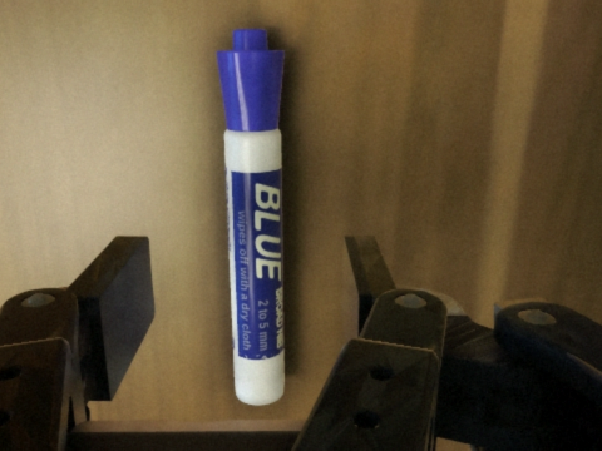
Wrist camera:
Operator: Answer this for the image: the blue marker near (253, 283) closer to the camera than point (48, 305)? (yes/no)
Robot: no
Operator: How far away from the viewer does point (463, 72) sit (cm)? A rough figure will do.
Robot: 18 centimetres
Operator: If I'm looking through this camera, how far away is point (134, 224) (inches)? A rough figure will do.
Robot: 7 inches
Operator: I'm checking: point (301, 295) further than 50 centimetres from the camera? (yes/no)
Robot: no
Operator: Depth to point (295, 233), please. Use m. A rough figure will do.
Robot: 0.19 metres
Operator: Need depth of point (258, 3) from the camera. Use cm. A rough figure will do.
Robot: 17 centimetres
